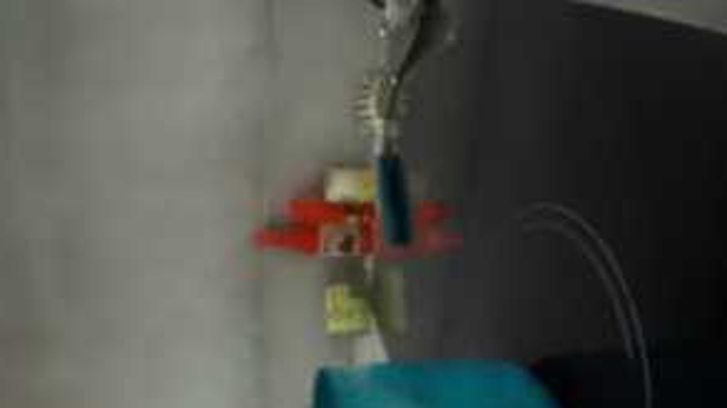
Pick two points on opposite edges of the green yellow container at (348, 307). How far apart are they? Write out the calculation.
Real size ≈ 6.4 cm
Edge pixels: (348, 268), (348, 337)
Apparent size = 337 − 268 = 69 px
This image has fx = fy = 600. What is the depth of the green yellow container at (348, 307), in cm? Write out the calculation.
Depth = focal length × real size ÷ apparent size = 600 × 6.4 ÷ 69 = 55.7 cm
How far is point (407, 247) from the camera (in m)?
0.410
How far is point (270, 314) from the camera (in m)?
0.594
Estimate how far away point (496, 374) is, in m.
0.204
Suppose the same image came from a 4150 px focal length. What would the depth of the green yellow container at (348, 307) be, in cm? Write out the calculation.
Depth = focal length × real size ÷ apparent size = 4150 × 6.4 ÷ 69 = 384.9 cm
